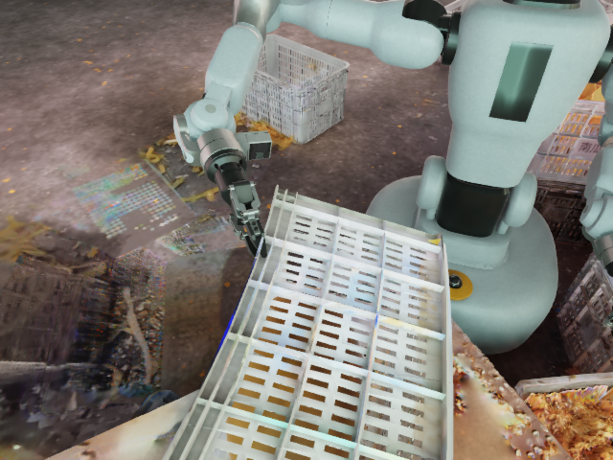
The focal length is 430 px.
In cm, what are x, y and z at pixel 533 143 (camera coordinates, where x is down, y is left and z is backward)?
(-18.0, -47.0, -89.0)

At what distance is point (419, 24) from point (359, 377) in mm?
682

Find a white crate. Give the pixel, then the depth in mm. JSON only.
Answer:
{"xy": [285, 104], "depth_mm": 1916}

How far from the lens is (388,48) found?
2.855 feet

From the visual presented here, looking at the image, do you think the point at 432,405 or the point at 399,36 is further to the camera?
the point at 399,36

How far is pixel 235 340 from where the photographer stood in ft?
1.65

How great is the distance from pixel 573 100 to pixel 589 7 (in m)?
0.16

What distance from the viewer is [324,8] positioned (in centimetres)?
87.9

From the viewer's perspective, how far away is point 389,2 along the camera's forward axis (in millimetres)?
868

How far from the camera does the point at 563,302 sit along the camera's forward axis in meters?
1.31

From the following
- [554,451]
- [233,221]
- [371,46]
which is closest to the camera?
[233,221]

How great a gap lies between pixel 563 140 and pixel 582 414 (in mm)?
804

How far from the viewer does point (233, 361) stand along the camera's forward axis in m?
0.50

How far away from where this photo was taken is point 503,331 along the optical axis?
108.9 centimetres

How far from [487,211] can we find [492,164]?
0.14 meters

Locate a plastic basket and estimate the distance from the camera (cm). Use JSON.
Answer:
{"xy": [431, 331], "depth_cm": 55.6}

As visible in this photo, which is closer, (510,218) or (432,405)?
(432,405)

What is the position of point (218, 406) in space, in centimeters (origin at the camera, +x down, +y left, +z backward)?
(18.7, 9.3, -45.4)

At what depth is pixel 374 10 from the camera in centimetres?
86.6
